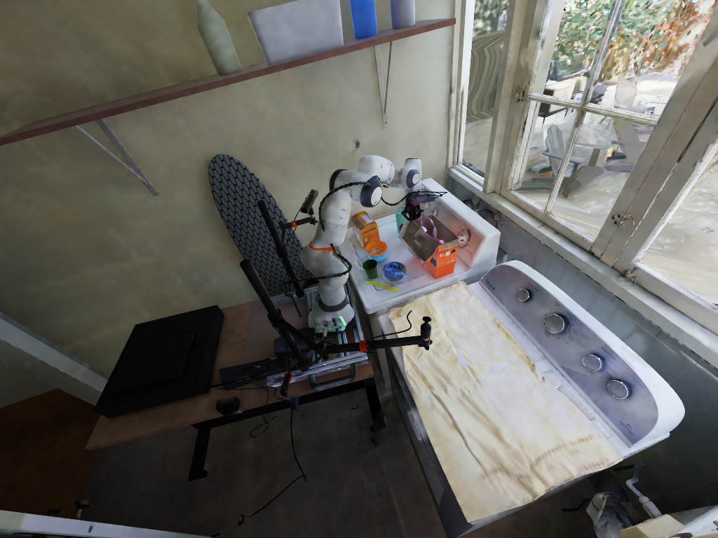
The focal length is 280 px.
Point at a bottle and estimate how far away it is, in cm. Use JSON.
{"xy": [217, 52], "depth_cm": 103.1}
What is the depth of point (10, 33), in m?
0.966
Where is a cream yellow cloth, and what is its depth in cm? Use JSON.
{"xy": [503, 442], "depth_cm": 84.9}
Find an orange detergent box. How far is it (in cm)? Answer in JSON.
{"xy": [443, 265], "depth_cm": 132.5}
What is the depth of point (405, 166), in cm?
133.4
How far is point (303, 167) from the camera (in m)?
1.550
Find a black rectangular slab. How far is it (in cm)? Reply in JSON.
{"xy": [146, 365], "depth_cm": 122.7}
